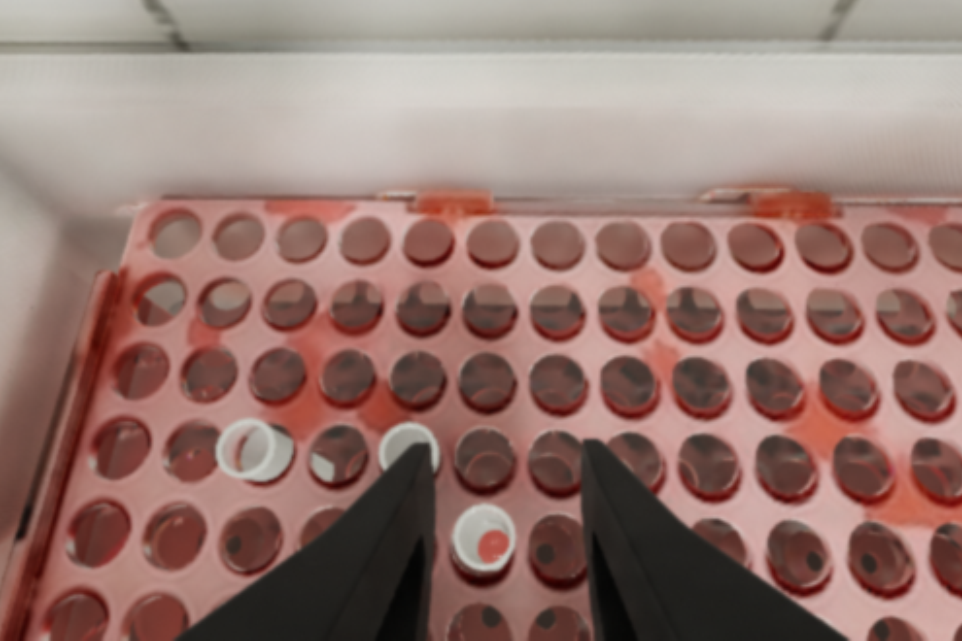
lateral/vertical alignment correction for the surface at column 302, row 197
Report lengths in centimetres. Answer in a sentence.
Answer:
The in-plane displacement between the gripper axis and the surface at column 302, row 197 amounts to 5.5 cm left and 2.3 cm up.
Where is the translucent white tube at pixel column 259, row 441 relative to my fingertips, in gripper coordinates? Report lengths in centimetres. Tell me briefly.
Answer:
You'd move 5.8 cm left, 2.2 cm down and 3.4 cm forward.
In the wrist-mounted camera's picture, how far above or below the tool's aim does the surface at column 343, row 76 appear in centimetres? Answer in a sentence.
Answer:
In the wrist view, the vertical jog that puts the tool tip in line with the surface at column 343, row 76 is 5.6 cm up.
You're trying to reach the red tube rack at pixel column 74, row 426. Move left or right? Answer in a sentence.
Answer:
Horizontally, the red tube rack at pixel column 74, row 426 is offset from the gripper to the left.
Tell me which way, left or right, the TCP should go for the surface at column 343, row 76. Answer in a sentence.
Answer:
Measured against the claw, the surface at column 343, row 76 lies left.
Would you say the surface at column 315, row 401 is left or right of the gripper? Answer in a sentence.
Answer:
The lateral correction needed for the surface at column 315, row 401 is to the left.
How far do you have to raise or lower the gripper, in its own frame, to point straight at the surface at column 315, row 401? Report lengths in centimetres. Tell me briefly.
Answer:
It's 1.0 cm down in the gripper's frame.
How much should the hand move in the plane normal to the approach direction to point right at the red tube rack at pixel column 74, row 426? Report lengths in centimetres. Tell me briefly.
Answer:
Move the gripper 9.6 cm left and 1.4 cm down.
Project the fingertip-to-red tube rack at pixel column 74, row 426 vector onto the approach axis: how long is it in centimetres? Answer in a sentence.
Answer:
Moving straight along its axis, the tool tip reaches the level of the red tube rack at pixel column 74, row 426 after 2.9 cm.
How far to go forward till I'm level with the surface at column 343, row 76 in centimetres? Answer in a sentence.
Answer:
For the fingertips to be even with the surface at column 343, row 76, the arm must advance 6.4 cm.
